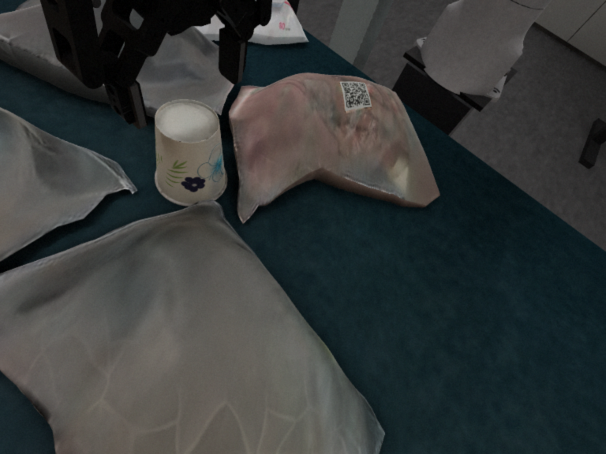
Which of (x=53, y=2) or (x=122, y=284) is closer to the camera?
(x=53, y=2)

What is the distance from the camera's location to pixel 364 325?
307 millimetres

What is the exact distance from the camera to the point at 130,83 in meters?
0.194

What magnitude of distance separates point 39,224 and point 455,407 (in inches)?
15.52

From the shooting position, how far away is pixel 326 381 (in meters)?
0.241

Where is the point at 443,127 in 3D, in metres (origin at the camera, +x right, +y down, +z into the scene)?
(0.264, -0.188, 0.603)

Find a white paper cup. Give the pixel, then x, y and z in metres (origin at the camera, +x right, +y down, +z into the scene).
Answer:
[180,180], at (-0.113, -0.043, 0.296)

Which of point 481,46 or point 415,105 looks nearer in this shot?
point 481,46

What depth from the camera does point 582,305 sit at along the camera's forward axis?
0.388 meters

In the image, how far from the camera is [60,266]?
250 millimetres

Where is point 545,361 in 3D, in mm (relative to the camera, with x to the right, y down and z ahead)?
(255, 141, 337)

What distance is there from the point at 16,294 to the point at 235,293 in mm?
157

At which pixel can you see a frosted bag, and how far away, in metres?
[341,147], 0.376 metres

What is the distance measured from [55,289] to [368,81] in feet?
1.314

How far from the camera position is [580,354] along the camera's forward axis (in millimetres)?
352

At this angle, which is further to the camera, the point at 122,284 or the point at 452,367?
the point at 452,367

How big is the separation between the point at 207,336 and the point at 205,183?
147mm

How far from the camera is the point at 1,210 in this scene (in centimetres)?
25.4

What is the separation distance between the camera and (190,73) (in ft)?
1.195
